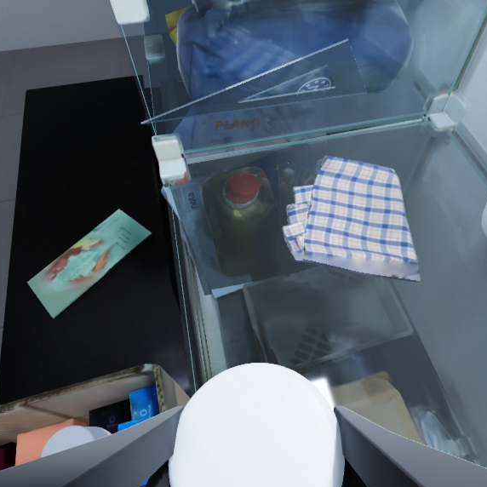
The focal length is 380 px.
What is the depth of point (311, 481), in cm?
9.2
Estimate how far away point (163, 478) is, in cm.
9.6
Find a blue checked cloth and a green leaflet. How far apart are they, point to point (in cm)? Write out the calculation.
Blue checked cloth: pixel (352, 223), depth ≈ 32.2 cm
Green leaflet: pixel (71, 264), depth ≈ 63.7 cm
Offset across the image ≈ 41.3 cm
Depth offset = 63.7 − 32.2 = 31.5 cm
Distance = √(offset across the image² + depth offset²) = √(41.3² + 31.5²) = 51.9 cm
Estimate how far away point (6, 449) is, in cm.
40.3
